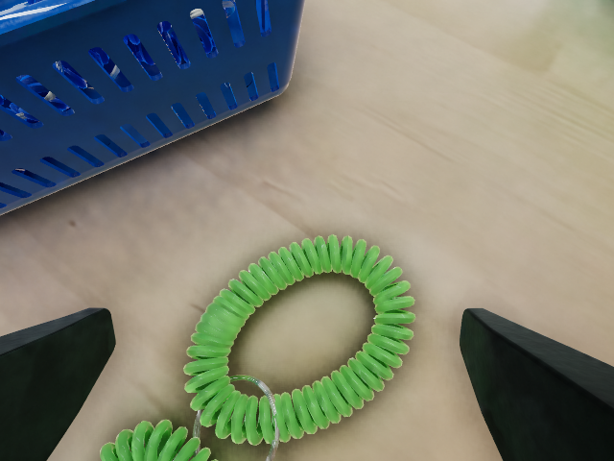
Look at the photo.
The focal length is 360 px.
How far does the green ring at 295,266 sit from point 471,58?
10 centimeters.
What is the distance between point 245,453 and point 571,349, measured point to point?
8 centimeters.
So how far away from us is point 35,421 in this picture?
7 centimeters.
